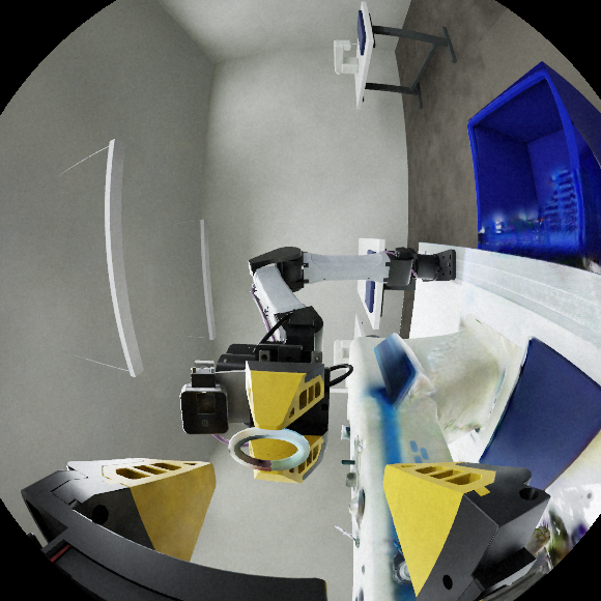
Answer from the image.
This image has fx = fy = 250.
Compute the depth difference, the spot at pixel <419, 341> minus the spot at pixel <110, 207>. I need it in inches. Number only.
-17.5
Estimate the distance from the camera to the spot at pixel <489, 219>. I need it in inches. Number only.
23.4
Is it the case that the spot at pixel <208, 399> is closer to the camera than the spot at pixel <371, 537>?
no
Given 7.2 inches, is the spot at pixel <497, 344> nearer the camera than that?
no
